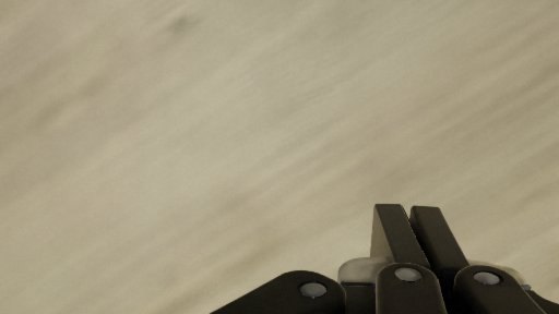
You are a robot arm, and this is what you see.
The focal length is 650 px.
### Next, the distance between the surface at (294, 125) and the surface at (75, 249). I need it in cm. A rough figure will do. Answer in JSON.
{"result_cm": 10}

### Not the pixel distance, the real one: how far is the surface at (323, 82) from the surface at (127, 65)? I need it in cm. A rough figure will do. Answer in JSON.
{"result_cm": 7}

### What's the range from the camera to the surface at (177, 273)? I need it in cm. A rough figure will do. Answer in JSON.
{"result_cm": 25}

